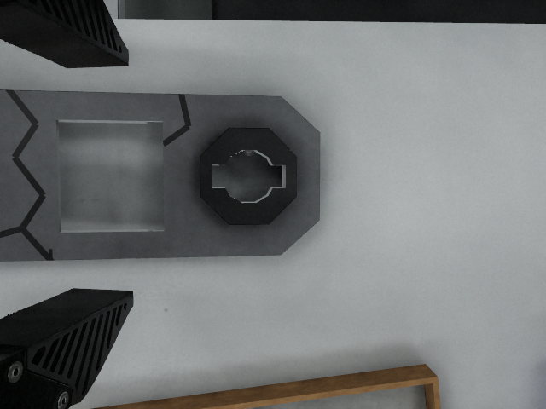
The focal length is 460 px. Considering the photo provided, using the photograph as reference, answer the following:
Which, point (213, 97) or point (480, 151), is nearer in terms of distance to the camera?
point (213, 97)

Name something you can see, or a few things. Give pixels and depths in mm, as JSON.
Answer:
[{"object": "grey cover", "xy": [193, 202], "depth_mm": 202}]

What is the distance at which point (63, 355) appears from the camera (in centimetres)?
13.6

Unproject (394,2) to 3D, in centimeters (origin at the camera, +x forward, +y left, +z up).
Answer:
(63.6, -16.9, 28.1)

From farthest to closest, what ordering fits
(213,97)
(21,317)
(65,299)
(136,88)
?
(136,88)
(213,97)
(65,299)
(21,317)

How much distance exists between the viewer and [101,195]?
0.752ft

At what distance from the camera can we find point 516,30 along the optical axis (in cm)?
23.5

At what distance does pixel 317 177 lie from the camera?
8.21 inches

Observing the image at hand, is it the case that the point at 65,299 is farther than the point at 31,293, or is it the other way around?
the point at 31,293

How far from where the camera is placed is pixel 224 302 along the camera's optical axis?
0.236 metres

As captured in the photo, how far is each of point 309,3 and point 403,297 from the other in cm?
50.9

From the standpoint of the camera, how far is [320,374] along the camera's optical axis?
0.240m

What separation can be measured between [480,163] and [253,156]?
0.118 meters

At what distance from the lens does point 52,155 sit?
19.3 centimetres

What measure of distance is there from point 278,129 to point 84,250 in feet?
0.327

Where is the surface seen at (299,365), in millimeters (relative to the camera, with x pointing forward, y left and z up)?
(239, -14, -85)

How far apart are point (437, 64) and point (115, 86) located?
0.163 m

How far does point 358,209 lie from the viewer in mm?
236
